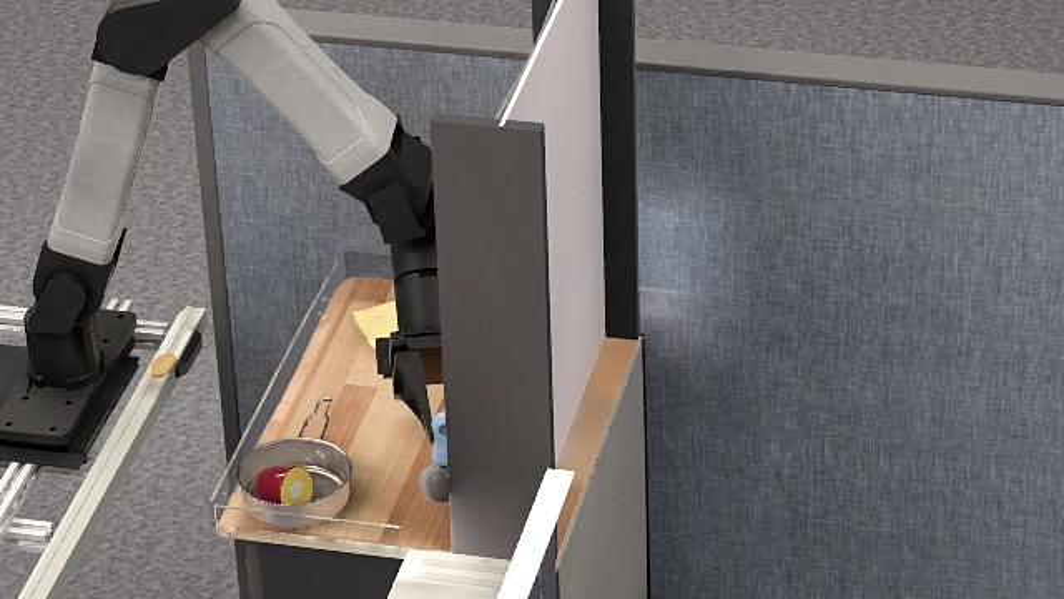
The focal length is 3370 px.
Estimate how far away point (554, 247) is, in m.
2.790
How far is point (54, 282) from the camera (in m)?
2.883
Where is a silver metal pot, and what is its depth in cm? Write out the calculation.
Position in the image: (330, 486)
Edge pixels: (239, 485), (343, 452)
Apparent span = √((343 − 239)² + (485 − 452)²) = 109 px
True span ≈ 9.2 cm
Depth = focal length × true span / apparent span = 3370 × 9.2 / 109 = 284.4 cm
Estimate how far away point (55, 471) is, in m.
2.958
